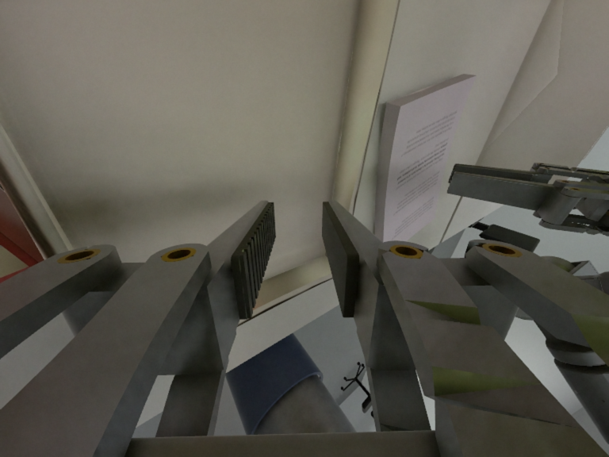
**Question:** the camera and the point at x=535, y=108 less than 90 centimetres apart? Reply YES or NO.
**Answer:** YES

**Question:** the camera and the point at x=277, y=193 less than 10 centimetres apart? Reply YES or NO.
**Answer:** NO

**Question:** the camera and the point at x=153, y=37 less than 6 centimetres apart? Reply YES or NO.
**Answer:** NO

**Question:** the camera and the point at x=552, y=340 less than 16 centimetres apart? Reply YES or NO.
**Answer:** NO

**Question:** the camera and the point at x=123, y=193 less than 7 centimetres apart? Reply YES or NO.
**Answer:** NO

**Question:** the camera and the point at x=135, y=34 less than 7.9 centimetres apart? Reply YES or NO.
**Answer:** NO

